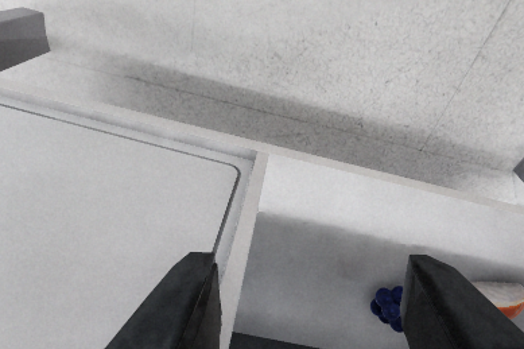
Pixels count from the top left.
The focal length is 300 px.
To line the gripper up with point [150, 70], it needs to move 7 inches left.
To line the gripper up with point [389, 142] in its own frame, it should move 5 inches right and 2 inches down.
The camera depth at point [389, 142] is 15 inches.
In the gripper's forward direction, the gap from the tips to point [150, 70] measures 11 inches.
